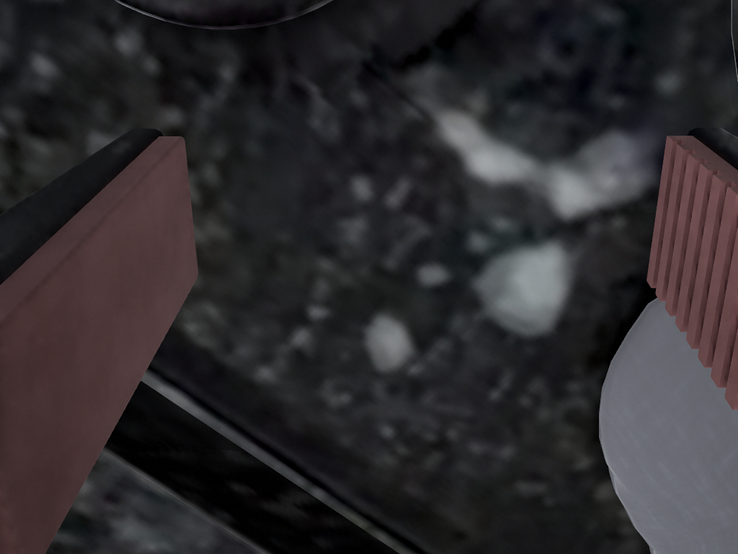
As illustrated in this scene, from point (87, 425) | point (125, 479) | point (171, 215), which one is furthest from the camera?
point (125, 479)

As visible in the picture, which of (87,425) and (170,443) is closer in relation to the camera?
(87,425)

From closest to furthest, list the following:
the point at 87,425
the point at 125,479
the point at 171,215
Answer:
the point at 87,425
the point at 171,215
the point at 125,479

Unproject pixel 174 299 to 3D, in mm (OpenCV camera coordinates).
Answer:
(-23, 3, 98)

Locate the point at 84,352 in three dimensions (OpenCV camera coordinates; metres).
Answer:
(-0.024, 0.006, 0.070)

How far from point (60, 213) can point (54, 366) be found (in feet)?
0.055

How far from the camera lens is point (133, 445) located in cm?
14.3

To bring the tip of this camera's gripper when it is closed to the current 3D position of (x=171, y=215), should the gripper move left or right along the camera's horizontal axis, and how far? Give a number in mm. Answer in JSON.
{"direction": "left", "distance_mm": 30}

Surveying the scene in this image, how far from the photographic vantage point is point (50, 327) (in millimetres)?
63

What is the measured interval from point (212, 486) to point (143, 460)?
0.046 ft

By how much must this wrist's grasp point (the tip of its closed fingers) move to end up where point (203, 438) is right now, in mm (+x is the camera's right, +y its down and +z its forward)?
(-38, 41, 47)

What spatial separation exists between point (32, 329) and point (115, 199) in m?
0.023

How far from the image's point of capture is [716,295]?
8.4cm

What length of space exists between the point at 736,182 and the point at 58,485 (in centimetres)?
6.9

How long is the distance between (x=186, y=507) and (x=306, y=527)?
0.027 meters

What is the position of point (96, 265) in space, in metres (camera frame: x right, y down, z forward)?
(-0.024, -0.001, 0.073)

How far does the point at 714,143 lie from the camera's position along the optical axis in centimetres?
9.4

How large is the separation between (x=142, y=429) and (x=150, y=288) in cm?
6.6

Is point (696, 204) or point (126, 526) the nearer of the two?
point (696, 204)

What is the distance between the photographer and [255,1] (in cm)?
12.3

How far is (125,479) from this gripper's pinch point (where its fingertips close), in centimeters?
7.2

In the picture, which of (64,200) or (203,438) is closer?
(64,200)

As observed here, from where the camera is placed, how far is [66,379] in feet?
0.218

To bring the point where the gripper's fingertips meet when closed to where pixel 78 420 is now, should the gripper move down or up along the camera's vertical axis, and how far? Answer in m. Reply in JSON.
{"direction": "down", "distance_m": 0.023}

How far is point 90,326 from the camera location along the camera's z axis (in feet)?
0.235

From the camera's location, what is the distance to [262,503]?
15.4 cm

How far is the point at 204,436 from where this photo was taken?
0.158 metres
